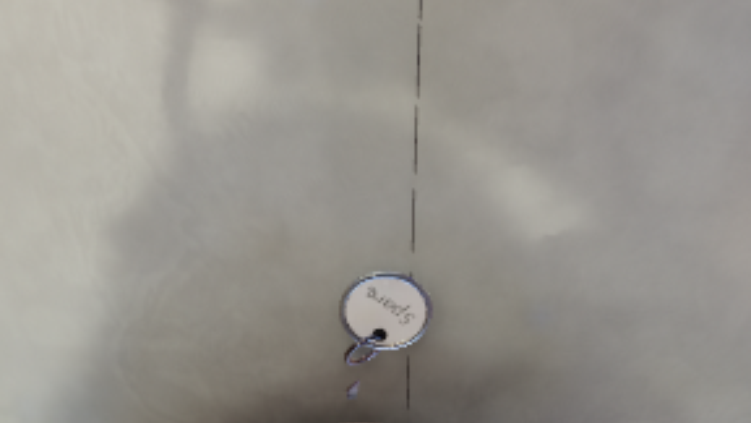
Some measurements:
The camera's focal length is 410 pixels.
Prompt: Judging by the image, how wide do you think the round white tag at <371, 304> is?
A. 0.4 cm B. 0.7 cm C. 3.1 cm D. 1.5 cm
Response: C. 3.1 cm

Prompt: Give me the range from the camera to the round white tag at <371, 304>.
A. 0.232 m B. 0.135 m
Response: B. 0.135 m

